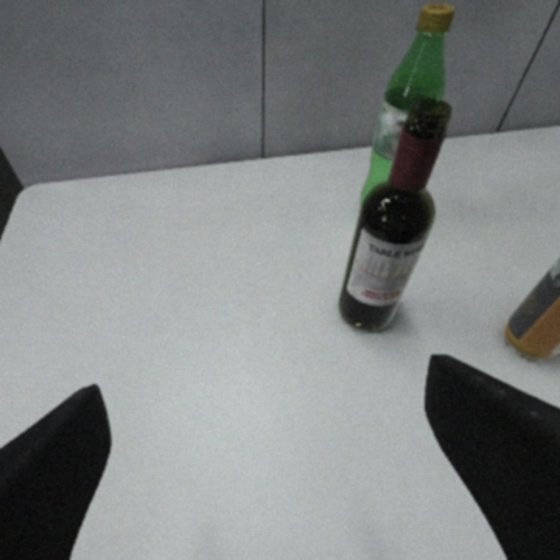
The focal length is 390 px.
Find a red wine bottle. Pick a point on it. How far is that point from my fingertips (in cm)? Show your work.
Where the fingertips would meet: at (263, 394), depth ≈ 12.4 cm
Red wine bottle: at (400, 238), depth ≈ 31.8 cm
Forward = object depth - fingertip depth = 31.8 - 12.4 = 19.4 cm
Right of the fingertips ≈ 12.0 cm
Down from the fingertips ≈ -7.0 cm
Distance = √(forward² + right² + down²) = √(19.4² + 12.0² + (-7.0)²) = 23.9 cm
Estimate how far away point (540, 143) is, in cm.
65.0
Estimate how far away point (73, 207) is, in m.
0.589
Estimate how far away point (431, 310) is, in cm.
44.5
